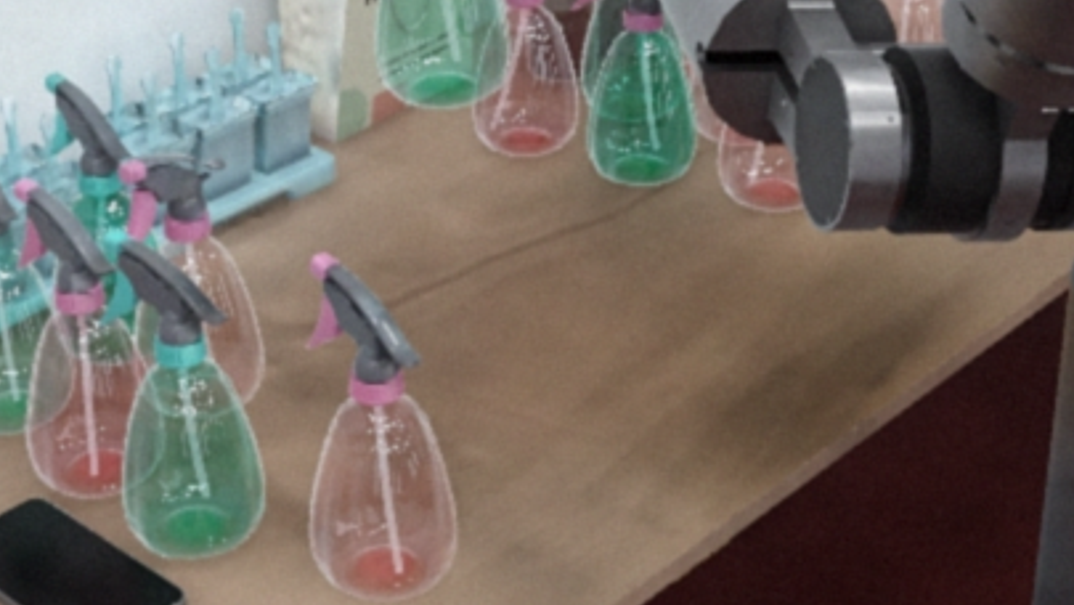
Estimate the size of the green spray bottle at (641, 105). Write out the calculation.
Physical size ≈ 12.3 cm
Edge pixels: (641, 32), (641, 185)
Size in the image = 185 - 32 = 153 px
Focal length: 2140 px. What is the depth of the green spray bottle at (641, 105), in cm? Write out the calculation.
Distance from the camera = focal length × physical size / size in the image = 2140 × 12.3 / 153 = 172.0 cm
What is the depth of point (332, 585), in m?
1.282
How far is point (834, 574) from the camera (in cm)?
245.4
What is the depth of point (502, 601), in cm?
126.1
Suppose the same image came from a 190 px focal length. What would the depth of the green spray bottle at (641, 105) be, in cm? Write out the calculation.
Distance from the camera = focal length × physical size / size in the image = 190 × 12.3 / 153 = 15.3 cm
